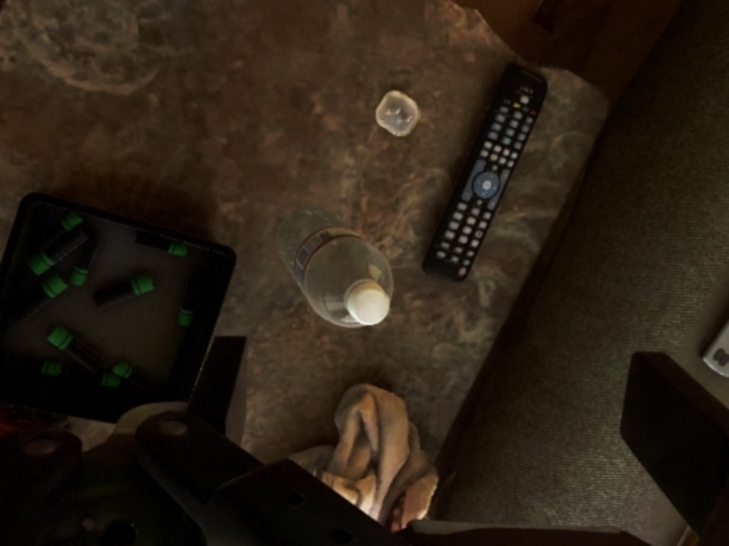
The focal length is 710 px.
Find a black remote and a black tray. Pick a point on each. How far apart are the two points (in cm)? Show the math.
Black remote: pixel (455, 238), depth ≈ 66.4 cm
Black tray: pixel (170, 359), depth ≈ 63.5 cm
Offset in the image plane ≈ 28.2 cm
Depth offset = 66.4 − 63.5 = 2.9 cm
Total distance = √(offset in the image plane² + depth offset²) = √(28.2² + 2.9²) = 28.3 cm
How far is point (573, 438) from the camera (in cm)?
63.0
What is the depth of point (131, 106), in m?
0.584
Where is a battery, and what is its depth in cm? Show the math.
Position in the image: (139, 286)
Edge pixels: (94, 301), (152, 280)
Size in pixels = √((152 − 94)² + (301 − 280)²) = 62 px
Real size ≈ 5.0 cm
Depth = focal length × real size ÷ size in pixels = 710 × 5.0 ÷ 62 = 57.3 cm
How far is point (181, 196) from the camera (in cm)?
61.1
